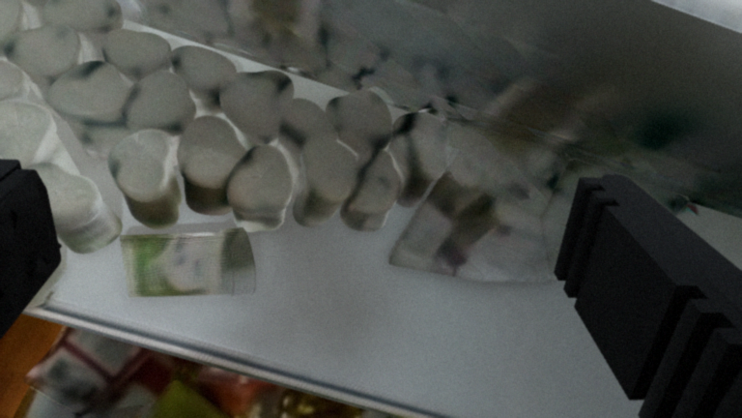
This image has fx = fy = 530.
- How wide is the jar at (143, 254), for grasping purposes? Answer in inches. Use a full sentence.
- The span of the jar at (143, 254) from edge to edge is 1.8 inches.
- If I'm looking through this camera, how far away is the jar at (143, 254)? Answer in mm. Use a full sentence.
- The distance from the camera to the jar at (143, 254) is 381 millimeters.
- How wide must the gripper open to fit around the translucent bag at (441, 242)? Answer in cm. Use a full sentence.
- The span of the translucent bag at (441, 242) from edge to edge is 12.5 centimeters.
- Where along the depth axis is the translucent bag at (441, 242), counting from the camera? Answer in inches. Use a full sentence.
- The range from the camera to the translucent bag at (441, 242) is 18.4 inches.
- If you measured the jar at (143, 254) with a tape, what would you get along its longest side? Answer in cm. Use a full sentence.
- The longest side of the jar at (143, 254) is approximately 9.0 centimeters.
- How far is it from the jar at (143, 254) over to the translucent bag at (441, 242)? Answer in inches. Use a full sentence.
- In the real scene, the jar at (143, 254) and the translucent bag at (441, 242) are separated by 9.5 inches, point to point.
